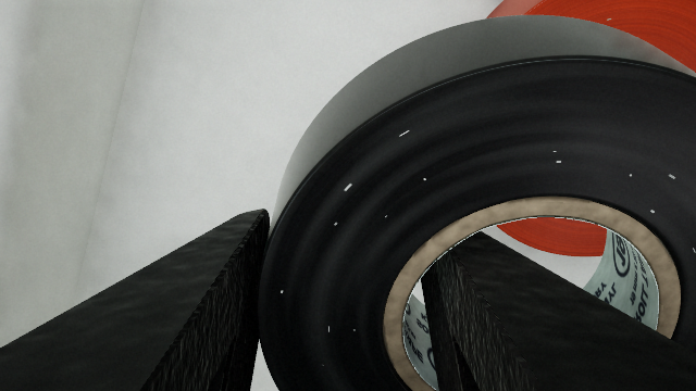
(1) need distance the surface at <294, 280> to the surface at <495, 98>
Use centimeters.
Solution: Best guess: 3.2 cm.
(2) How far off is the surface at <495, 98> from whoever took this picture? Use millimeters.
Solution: The depth is 64 mm.
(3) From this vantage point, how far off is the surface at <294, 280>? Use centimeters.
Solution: Approximately 7.5 cm.
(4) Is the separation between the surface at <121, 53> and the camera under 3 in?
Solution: no
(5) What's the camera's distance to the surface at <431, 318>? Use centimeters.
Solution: About 8.7 cm from the camera.
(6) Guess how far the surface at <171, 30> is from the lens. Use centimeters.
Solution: It's about 15.8 cm away.
